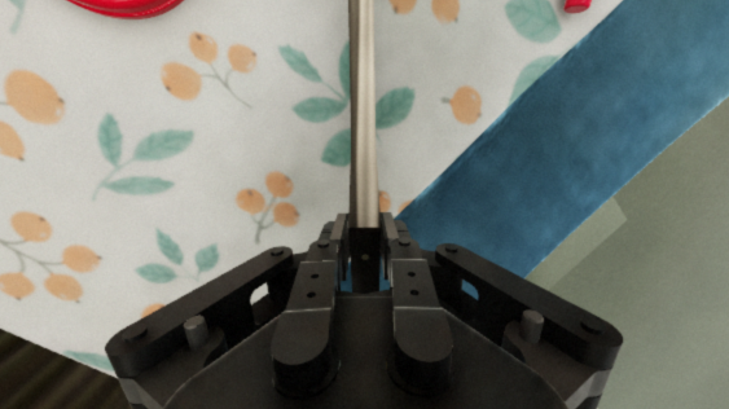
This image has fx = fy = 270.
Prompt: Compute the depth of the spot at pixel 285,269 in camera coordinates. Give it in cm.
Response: Roughly 10.5 cm

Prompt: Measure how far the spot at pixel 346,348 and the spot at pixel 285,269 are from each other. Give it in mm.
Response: Roughly 50 mm

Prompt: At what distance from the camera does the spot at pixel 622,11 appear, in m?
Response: Roughly 0.191 m

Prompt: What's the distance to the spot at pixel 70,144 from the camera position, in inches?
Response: Roughly 6.3 in

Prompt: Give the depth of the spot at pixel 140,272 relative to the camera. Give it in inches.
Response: Roughly 7.5 in

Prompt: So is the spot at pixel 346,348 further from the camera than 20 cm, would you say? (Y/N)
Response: N

